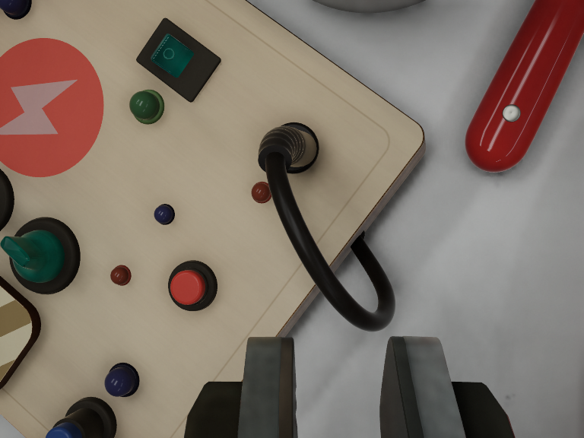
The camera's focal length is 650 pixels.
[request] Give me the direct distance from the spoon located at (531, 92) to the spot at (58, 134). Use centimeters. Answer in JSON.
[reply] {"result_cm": 13.7}
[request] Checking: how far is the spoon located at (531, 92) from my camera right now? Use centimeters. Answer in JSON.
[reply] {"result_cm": 18.2}
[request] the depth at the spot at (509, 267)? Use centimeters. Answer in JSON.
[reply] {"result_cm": 19.4}
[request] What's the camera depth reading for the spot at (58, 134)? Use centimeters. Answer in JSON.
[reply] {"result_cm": 19.4}
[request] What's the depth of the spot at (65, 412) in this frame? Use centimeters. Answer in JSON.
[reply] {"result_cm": 19.4}
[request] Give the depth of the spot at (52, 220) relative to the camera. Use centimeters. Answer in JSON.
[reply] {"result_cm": 19.3}
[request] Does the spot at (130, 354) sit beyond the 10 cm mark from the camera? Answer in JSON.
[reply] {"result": true}
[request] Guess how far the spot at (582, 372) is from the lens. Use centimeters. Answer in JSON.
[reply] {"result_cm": 19.0}
